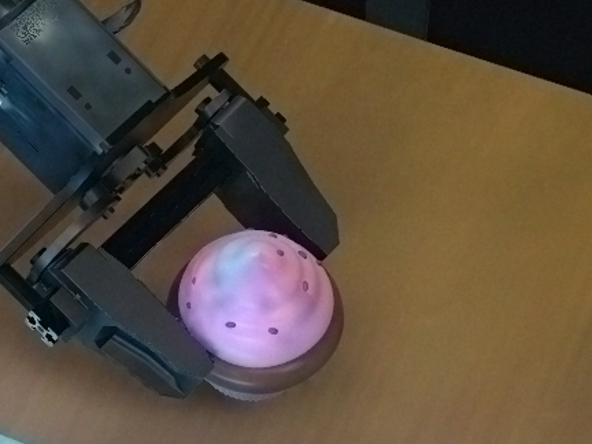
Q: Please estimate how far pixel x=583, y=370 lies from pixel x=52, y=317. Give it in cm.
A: I'd say 16.7 centimetres.
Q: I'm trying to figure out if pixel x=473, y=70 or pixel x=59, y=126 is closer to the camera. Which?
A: It's pixel x=59, y=126.
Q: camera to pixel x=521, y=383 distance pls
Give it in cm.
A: I'd estimate 75.5 centimetres.
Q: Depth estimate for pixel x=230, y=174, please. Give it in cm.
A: 72.5 centimetres, roughly.
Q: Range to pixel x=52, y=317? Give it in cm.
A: I'd say 69.5 centimetres.
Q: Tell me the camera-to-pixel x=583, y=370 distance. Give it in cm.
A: 75.8 centimetres.
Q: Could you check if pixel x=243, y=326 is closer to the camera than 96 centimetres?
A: Yes.
